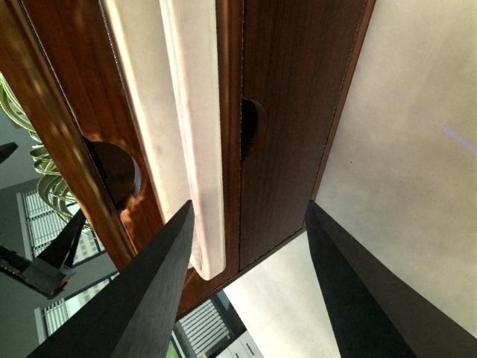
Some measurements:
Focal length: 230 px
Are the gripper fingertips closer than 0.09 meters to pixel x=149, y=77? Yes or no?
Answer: yes
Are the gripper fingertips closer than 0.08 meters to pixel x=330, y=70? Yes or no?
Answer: no
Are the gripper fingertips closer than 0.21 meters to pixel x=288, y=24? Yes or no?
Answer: yes
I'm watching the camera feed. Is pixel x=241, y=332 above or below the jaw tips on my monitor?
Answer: below
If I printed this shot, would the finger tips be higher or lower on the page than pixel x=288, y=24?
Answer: lower
